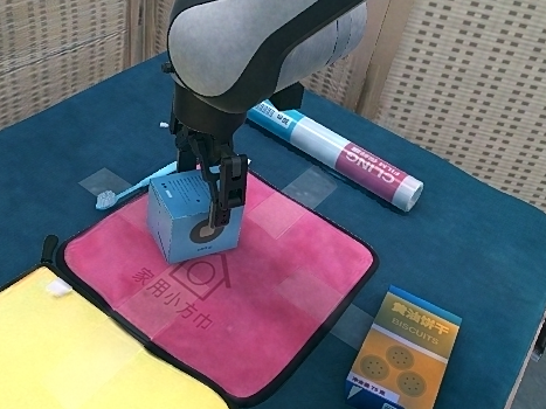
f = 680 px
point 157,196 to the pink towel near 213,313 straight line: 14cm
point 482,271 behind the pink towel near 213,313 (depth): 12cm
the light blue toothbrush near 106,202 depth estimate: 82cm
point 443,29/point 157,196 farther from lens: point 443,29
